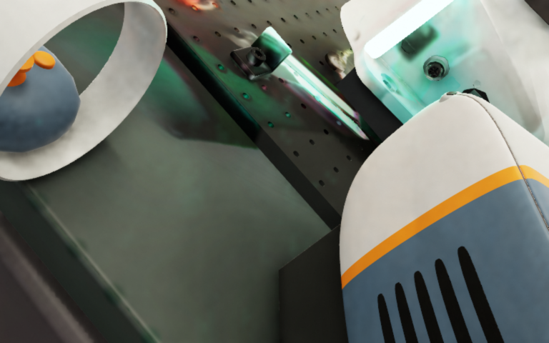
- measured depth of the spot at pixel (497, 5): 33 centimetres
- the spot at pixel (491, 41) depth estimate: 33 centimetres
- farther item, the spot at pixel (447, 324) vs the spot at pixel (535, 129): the spot at pixel (535, 129)
